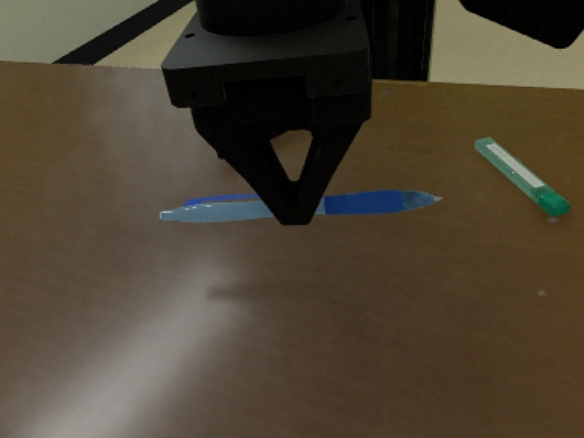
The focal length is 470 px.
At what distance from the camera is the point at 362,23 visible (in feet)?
0.515

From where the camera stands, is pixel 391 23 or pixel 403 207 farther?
pixel 391 23

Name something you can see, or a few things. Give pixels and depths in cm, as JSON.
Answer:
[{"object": "clear green lead case", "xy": [510, 168], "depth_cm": 30.1}, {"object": "blue ballpoint pen", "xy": [394, 199], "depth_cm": 23.0}]

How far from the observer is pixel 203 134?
186 millimetres

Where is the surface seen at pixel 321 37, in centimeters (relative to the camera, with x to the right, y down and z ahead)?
(0.9, -5.8, 15.1)

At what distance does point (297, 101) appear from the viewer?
0.570ft

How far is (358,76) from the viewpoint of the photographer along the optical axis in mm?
144

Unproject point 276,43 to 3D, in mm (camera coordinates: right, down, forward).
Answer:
(-5, -56, 151)

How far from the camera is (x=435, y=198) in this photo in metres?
0.232

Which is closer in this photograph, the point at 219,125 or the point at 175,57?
the point at 175,57

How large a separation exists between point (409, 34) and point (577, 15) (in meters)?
0.542

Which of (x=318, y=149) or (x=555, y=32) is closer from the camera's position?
(x=555, y=32)

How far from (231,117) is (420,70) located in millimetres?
563

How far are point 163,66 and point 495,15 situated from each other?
10.9 cm

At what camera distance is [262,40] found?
155mm

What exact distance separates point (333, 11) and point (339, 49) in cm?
3.1

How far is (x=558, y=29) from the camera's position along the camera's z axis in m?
0.162

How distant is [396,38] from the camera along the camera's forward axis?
0.659m
